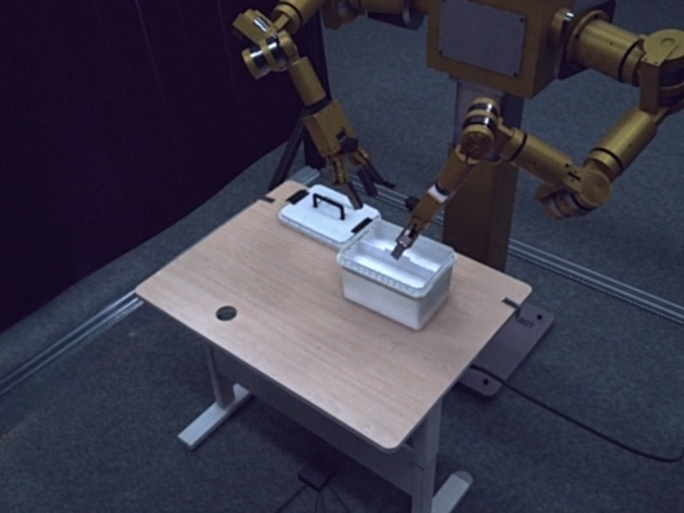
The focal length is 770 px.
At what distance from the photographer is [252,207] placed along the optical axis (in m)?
2.17

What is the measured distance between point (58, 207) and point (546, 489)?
6.224ft

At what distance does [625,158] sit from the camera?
159.3cm

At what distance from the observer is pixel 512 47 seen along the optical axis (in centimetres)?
182.4

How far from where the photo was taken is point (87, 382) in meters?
2.54

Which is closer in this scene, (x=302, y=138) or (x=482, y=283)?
(x=482, y=283)

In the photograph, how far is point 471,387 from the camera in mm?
2403

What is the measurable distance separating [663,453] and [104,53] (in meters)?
2.21

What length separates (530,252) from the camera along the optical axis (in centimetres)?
290.3

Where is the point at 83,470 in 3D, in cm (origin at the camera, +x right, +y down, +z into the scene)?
(-76.4, 63.2, 227.4)

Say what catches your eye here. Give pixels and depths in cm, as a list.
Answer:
- white storage box (369, 282): 177.5 cm

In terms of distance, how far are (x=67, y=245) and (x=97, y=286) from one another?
0.19 meters

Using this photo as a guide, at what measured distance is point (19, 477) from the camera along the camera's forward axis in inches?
89.17

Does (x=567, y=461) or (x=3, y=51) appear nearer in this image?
(x=567, y=461)

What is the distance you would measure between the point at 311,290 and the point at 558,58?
2.601 feet

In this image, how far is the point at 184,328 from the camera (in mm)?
2706

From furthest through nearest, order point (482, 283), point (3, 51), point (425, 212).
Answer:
point (3, 51) > point (482, 283) > point (425, 212)

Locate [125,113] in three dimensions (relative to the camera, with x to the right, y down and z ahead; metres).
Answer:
(-0.791, -0.522, 2.823)
